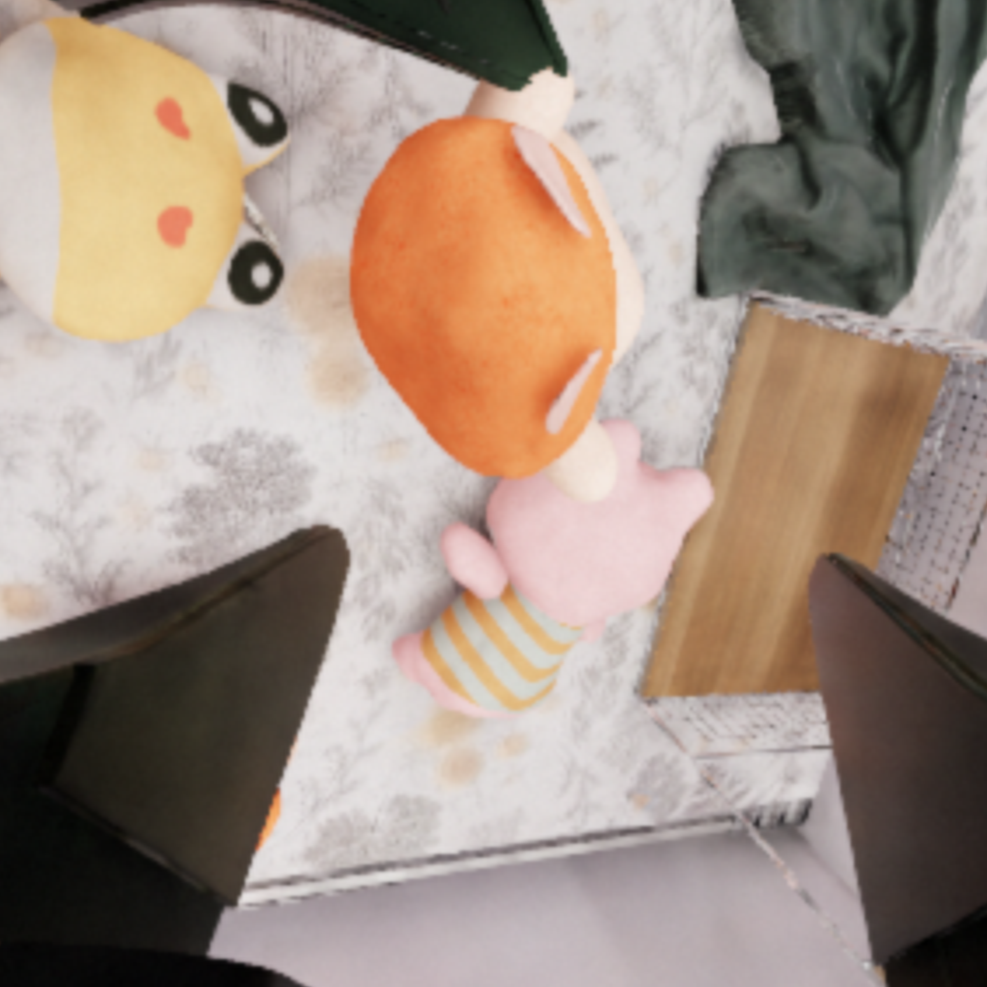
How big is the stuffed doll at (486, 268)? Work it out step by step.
True size ≈ 11.8 cm
Endpoints: (436, 119), (564, 496)
Size in pixels = √((564 - 436)² + (496 - 119)²) = 398 px
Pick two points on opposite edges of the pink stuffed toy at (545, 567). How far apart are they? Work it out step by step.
True size ≈ 18.1 cm
Endpoints: (420, 684), (653, 466)
Size in pixels = √((653 - 420)² + (684 - 466)²) = 319 px
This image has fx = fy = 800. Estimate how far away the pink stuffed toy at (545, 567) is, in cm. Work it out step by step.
Distance = focal length · true size / size in pixels = 800 · 18.1 / 319 = 45.4 cm
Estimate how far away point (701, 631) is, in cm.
58.3
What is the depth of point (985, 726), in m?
0.086
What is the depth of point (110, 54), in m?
0.289
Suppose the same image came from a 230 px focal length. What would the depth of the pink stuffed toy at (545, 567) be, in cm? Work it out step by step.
Distance = focal length · true size / size in pixels = 230 · 18.1 / 319 = 13.1 cm
